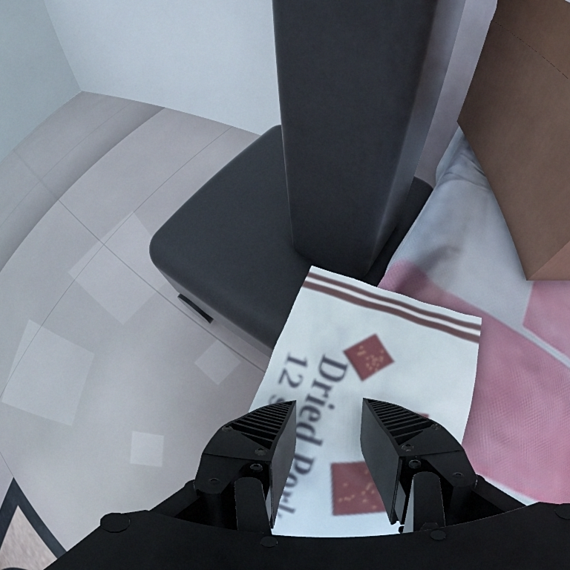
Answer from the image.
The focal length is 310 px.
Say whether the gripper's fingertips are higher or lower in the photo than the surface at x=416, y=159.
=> In the photo, the gripper's fingertips appear lower than the surface at x=416, y=159.
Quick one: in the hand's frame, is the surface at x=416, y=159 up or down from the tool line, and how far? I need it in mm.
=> It's 250 mm up.
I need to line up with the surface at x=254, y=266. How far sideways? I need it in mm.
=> Around 112 mm to the left.
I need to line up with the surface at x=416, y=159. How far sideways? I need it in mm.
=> Around 127 mm to the right.
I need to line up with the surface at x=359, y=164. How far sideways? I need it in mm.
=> Around 34 mm to the right.
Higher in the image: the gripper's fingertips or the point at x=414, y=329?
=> The point at x=414, y=329 is higher in the image.
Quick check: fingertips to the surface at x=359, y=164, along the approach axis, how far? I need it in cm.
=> 12.8 cm forward.
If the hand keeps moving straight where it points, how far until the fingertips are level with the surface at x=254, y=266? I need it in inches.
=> Approximately 13.7 in.
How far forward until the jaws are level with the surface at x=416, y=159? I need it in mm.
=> 224 mm.
